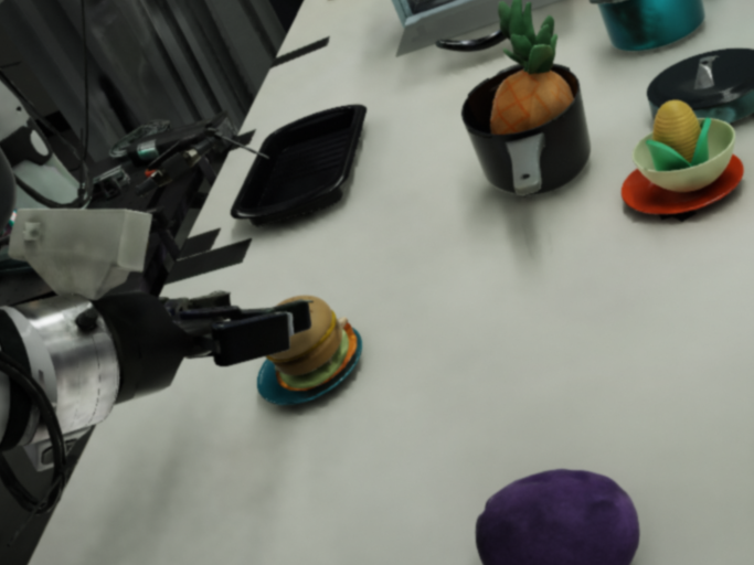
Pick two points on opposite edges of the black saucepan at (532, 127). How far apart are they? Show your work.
Actual size ≈ 10.7 cm
Endpoints: (474, 150), (583, 108)
Size in pixels = √((583 − 474)² + (150 − 108)²) = 117 px
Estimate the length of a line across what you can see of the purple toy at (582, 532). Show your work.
Actual size ≈ 8.7 cm
Endpoints: (481, 562), (638, 517)
Size in pixels = √((638 − 481)² + (562 − 517)²) = 163 px
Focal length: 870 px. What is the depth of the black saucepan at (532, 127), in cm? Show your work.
Distance = focal length × actual size ÷ size in pixels = 870 × 10.7 ÷ 117 = 79.6 cm
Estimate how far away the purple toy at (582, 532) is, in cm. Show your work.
Distance = focal length × actual size ÷ size in pixels = 870 × 8.7 ÷ 163 = 46.4 cm
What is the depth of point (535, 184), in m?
0.74
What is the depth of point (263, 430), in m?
0.72
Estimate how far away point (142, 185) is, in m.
0.69
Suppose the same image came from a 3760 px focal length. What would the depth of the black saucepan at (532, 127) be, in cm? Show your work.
Distance = focal length × actual size ÷ size in pixels = 3760 × 10.7 ÷ 117 = 343.9 cm
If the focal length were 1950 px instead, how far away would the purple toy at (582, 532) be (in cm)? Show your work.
Distance = focal length × actual size ÷ size in pixels = 1950 × 8.7 ÷ 163 = 104.1 cm
